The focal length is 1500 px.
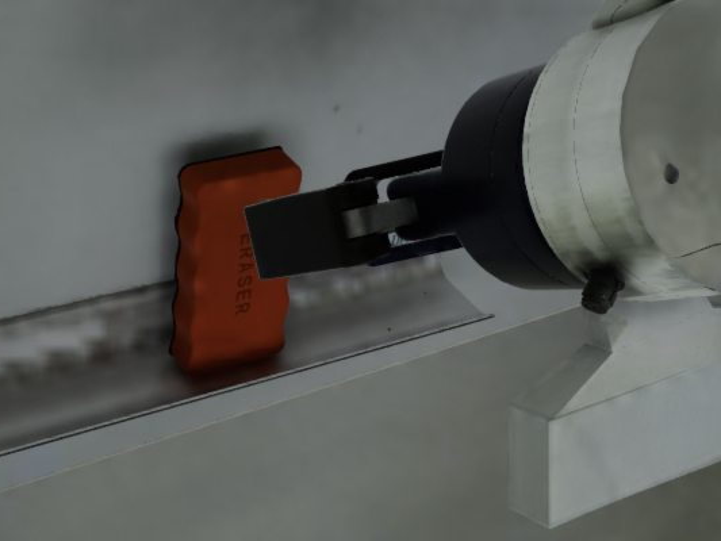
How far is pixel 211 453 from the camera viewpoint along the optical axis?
2.835 ft

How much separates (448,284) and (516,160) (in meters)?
0.380

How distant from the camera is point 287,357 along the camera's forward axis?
30.04 inches

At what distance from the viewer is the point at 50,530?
82.7 cm

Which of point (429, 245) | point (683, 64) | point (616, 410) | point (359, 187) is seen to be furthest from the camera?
point (429, 245)

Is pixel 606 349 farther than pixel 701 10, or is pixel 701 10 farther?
pixel 606 349

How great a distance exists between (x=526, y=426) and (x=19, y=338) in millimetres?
340

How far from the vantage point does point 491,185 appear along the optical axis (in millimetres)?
470

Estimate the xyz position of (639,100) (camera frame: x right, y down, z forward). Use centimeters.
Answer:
(7.5, -4.5, 40.1)

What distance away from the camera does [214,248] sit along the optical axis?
0.702 m

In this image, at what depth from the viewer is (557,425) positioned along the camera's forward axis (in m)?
0.440

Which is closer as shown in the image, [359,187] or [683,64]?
[683,64]

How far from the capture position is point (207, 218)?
0.690 metres

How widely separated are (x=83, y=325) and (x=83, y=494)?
0.451 ft

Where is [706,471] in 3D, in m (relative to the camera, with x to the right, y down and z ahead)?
(0.269, 0.156, 1.165)

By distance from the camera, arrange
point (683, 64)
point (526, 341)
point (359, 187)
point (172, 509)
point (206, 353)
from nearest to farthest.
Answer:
point (683, 64)
point (359, 187)
point (206, 353)
point (172, 509)
point (526, 341)

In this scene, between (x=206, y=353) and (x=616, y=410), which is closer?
(x=616, y=410)

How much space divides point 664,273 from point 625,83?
5.6cm

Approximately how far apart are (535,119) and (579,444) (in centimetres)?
9.7

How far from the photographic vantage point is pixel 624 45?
420 mm

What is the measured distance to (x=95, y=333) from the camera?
0.737 m

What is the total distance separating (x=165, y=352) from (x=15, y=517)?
0.137 metres

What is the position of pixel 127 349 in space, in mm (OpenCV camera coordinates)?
(-116, 39, 748)
